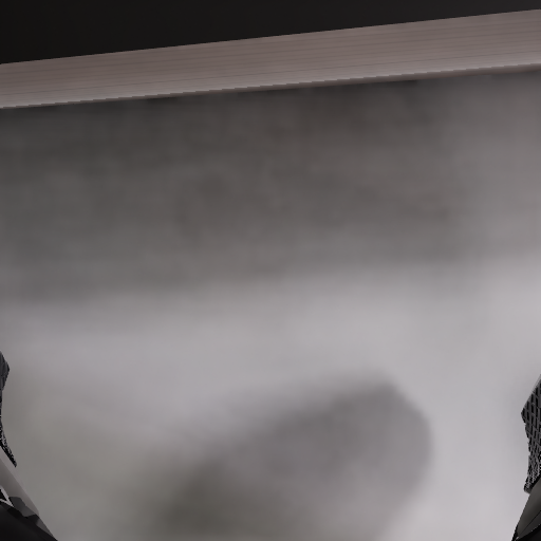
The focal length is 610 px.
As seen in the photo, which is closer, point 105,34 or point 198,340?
point 105,34

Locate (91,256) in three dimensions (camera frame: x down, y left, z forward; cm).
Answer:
(-0.4, 4.6, 15.8)

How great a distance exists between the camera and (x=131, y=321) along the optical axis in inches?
6.22

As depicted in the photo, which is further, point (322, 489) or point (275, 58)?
point (322, 489)

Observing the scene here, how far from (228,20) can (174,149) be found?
67 millimetres

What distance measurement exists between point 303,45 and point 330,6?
0.083ft

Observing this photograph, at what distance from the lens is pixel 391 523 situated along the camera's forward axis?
15.7cm

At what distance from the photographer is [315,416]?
158 mm

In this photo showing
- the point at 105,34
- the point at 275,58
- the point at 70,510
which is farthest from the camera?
the point at 70,510

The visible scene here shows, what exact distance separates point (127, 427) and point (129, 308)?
31mm

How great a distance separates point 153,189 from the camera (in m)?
0.159

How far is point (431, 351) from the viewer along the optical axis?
0.158 m

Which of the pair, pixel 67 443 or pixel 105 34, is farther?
pixel 67 443

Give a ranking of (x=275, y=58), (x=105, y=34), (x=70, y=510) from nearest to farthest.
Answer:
(x=105, y=34) → (x=275, y=58) → (x=70, y=510)

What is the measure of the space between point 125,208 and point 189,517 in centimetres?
8.1

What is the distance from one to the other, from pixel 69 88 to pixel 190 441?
9.0cm

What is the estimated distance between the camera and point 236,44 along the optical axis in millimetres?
116

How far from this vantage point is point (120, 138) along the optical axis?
0.522 ft

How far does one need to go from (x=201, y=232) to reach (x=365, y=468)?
0.074 m

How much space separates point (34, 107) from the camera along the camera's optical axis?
0.522 ft

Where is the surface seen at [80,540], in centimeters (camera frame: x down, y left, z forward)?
(6.9, 4.9, 15.7)

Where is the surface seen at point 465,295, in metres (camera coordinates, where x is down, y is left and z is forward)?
(0.006, -0.050, 0.158)

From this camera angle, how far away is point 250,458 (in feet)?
0.516
